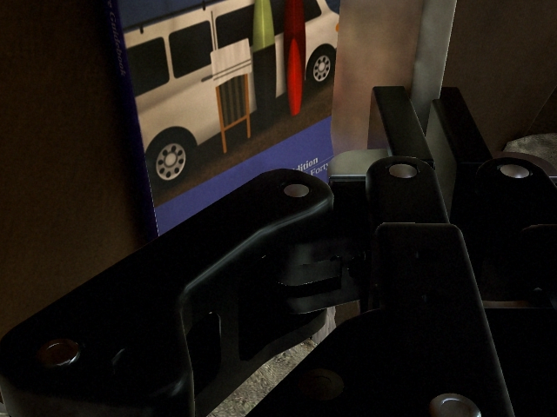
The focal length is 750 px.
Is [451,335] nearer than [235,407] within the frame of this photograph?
Yes

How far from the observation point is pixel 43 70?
27.9cm

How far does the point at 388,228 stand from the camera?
10.3cm

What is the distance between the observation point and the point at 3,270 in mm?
300

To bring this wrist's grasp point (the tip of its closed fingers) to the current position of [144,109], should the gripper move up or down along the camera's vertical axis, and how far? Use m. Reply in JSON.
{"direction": "up", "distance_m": 0.021}

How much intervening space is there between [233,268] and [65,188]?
0.704ft

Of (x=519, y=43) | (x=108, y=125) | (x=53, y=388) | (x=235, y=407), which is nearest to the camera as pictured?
(x=53, y=388)

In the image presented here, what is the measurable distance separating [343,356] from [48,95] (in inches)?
8.79

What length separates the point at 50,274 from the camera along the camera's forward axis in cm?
31.3

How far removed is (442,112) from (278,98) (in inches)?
7.91

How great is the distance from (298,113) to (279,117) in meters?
0.012

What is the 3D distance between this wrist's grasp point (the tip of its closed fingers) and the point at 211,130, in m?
0.167

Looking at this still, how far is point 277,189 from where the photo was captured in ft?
0.391

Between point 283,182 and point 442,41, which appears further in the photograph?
point 442,41

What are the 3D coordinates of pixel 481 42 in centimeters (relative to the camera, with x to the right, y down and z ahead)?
(12.7, -10.4, 47.2)

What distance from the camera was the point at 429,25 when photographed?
14.6cm

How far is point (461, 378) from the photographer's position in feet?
0.259

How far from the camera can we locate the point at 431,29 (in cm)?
14.7

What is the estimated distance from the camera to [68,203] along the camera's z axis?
12.08 inches

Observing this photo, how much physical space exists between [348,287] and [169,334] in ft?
0.145

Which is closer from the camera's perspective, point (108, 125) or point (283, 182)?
point (283, 182)

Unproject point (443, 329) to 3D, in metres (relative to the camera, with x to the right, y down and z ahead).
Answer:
(0.019, 0.014, 0.085)

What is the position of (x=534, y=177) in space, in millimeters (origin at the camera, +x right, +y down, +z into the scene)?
(42, -5, 123)

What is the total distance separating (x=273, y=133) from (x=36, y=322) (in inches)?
10.60

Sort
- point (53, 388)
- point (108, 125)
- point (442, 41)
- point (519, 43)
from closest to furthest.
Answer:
1. point (53, 388)
2. point (442, 41)
3. point (108, 125)
4. point (519, 43)

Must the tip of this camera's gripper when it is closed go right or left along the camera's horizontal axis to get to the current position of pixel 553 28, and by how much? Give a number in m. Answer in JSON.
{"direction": "right", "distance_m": 0.167}

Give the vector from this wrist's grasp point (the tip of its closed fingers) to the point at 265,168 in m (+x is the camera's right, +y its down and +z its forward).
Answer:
(-0.036, -0.001, 0.191)
